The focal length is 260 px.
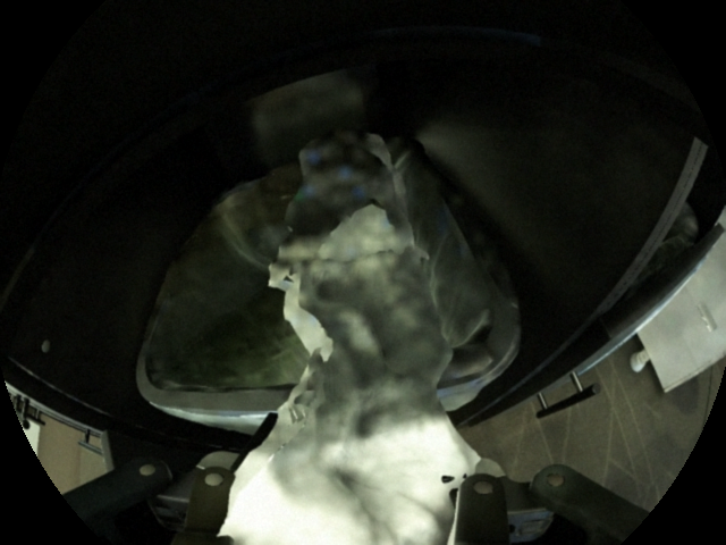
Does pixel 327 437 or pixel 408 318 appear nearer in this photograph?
pixel 327 437

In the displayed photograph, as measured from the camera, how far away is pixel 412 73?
28.2 centimetres

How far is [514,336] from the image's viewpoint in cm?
16.0

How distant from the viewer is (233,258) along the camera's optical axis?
0.395m

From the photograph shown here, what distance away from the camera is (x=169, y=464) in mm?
177

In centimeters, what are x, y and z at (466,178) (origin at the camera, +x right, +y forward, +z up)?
(11.5, 25.7, 10.4)

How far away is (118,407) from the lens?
0.156 metres

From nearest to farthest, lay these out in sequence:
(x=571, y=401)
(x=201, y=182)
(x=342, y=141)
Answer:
(x=342, y=141)
(x=571, y=401)
(x=201, y=182)

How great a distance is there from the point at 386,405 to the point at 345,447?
0.060 ft

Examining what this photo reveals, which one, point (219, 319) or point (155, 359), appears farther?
point (219, 319)

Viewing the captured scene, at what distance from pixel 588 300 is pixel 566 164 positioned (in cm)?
8.5

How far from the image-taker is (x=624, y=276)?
3.51 inches

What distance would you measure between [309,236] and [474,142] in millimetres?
198

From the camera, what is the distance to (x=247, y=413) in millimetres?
166

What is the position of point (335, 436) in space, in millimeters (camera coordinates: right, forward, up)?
(-8, 63, -47)

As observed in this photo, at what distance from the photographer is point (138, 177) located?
0.259m

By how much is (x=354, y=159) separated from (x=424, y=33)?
55.8cm
